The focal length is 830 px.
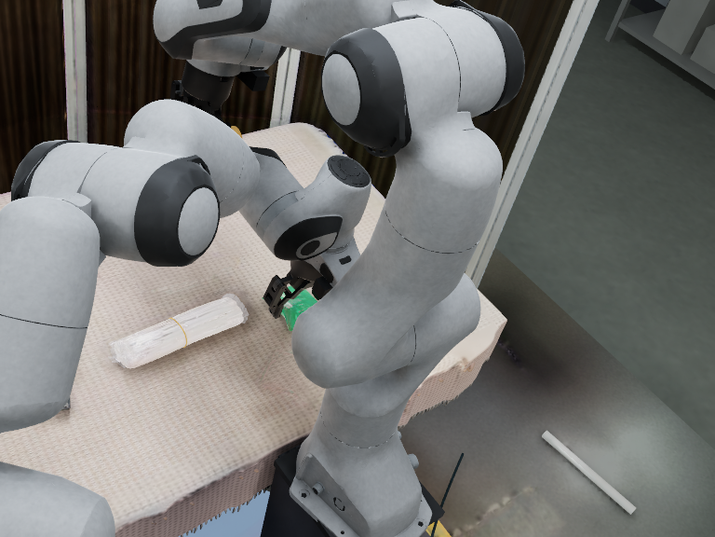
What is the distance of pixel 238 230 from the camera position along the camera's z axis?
1584mm

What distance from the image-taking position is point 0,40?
1.787 metres

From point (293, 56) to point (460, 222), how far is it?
1039 mm

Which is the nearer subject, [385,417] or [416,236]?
[416,236]

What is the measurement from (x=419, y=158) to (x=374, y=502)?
0.544 m

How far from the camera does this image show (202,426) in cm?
126.6

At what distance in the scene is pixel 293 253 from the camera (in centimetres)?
117.4

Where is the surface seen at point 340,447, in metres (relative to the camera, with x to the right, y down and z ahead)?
(-0.023, 0.244, 1.127)

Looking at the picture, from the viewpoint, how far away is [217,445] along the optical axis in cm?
124.7

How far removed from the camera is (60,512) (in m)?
0.724

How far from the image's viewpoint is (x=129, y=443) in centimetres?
122.2

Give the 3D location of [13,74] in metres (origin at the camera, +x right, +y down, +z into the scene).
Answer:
(-0.780, -0.440, 1.877)

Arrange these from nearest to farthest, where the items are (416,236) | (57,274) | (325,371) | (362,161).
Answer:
(57,274), (416,236), (325,371), (362,161)

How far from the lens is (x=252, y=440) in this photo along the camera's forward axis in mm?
1265

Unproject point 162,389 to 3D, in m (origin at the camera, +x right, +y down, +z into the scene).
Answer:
(-0.306, 0.189, 1.299)

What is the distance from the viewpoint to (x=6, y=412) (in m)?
0.711

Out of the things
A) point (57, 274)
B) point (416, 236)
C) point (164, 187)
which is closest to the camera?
point (57, 274)

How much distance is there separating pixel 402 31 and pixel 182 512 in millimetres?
776

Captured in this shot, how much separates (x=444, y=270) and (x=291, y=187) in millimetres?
383

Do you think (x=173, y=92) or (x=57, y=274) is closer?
(x=57, y=274)

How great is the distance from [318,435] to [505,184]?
44.31 inches

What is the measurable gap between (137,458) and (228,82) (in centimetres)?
57.0

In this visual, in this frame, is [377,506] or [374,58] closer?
[374,58]
